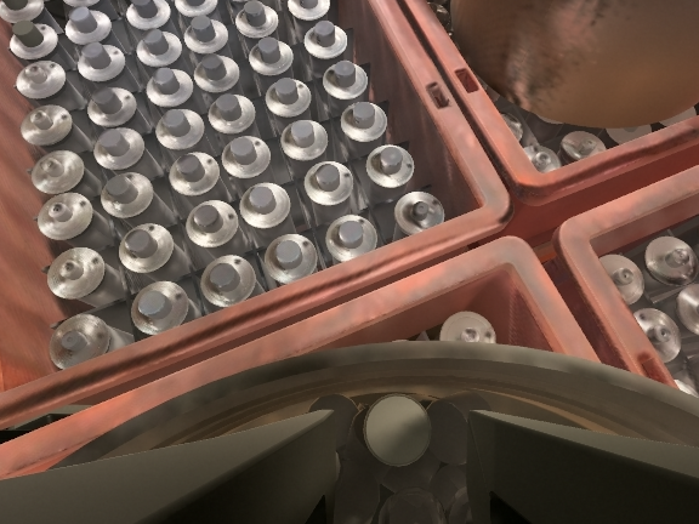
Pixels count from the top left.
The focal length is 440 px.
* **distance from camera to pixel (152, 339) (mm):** 220
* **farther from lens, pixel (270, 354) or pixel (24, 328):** pixel (24, 328)
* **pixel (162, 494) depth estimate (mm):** 21
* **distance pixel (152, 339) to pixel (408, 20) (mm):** 252
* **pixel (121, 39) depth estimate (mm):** 382
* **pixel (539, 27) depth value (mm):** 244
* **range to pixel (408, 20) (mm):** 290
